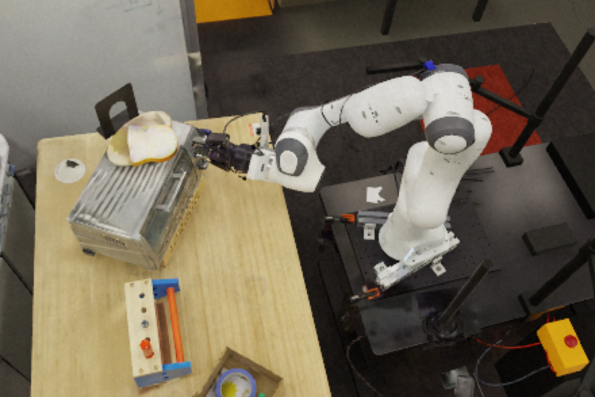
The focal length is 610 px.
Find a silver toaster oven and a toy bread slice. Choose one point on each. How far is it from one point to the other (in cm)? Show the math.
Silver toaster oven: pixel (144, 194), depth ≈ 161.8 cm
Toy bread slice: pixel (156, 142), depth ≈ 166.0 cm
Gap across the image ≈ 14.0 cm
Depth gap = 166.0 - 161.8 = 4.2 cm
Straight-line distance = √(gap across the image² + depth gap²) = √(14.0² + 4.2²) = 14.6 cm
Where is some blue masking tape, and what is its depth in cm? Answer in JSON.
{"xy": [252, 381], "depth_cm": 157.1}
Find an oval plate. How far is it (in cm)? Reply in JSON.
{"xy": [154, 118], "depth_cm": 173.5}
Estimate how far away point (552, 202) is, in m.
2.122
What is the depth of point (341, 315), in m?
2.398
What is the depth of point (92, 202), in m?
1.591
